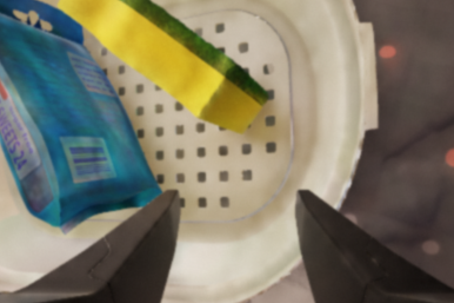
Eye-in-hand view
Prompt: the move, not forward, that aims the claw at the yellow sponge? In inches, please. No need to be exact.
Response: 1 to the left, 2 up

Prompt: the move, not forward, that aims the claw at the blue package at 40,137? In inches, please. No need to be exact.
Response: 4 to the left, 0 up

Prompt: how far are the fingertips from the point at 314,1? In inches, please. No need to be exact. Number only.
Response: 5

Prompt: Can you confirm the point at 149,118 lies to the right of the end effector?
Response: no

